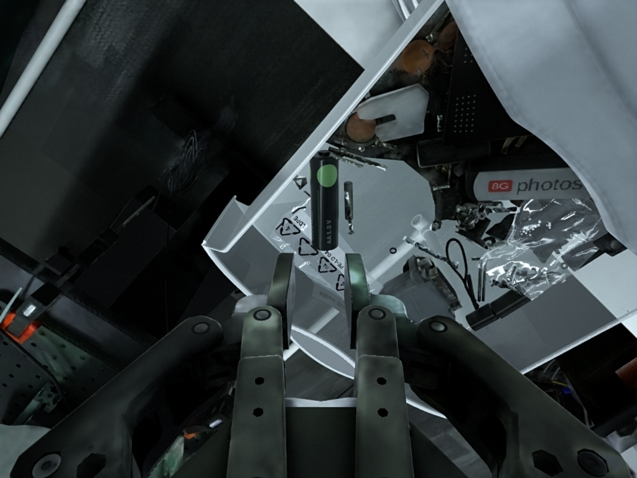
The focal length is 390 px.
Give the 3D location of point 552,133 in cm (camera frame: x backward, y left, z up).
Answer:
(-11.7, -7.0, 3.2)

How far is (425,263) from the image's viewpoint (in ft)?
0.664

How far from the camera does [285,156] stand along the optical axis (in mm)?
1127

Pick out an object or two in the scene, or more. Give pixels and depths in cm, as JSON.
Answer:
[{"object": "twist tie", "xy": [466, 278], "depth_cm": 21.2}, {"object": "battery", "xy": [324, 213], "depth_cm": 19.1}]

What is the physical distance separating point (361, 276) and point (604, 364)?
1106 mm

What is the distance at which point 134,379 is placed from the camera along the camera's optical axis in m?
0.103

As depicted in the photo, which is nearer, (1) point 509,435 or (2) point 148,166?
(1) point 509,435

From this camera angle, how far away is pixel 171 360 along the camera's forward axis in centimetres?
10.9

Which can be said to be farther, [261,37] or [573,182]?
[261,37]

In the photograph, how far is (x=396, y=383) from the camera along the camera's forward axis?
0.097 m

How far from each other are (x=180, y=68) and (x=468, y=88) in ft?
3.477

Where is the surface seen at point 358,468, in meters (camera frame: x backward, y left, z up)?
(-0.079, -0.008, -0.047)

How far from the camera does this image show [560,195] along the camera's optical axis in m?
0.169

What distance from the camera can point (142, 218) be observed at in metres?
1.096

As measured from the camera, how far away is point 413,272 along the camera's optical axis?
0.655 feet

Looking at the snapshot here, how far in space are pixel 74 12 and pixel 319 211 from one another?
113.4cm

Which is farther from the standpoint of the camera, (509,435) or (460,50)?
(460,50)

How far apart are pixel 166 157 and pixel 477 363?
1202 millimetres
